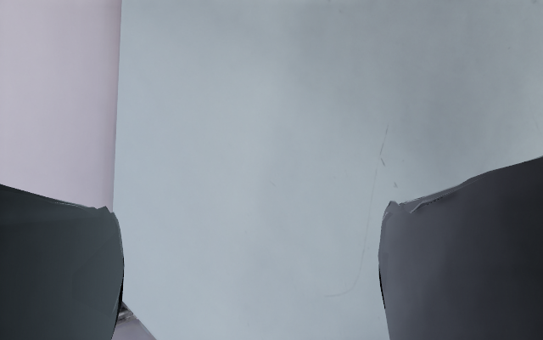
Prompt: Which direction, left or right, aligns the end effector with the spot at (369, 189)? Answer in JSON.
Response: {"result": "right"}

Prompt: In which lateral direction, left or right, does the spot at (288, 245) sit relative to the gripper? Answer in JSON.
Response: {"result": "right"}

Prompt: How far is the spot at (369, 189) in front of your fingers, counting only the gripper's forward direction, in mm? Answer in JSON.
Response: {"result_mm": 288}

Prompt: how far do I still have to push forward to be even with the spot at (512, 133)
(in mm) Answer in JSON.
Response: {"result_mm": 232}

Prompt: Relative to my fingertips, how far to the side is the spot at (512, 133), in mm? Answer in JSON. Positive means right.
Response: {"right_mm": 150}

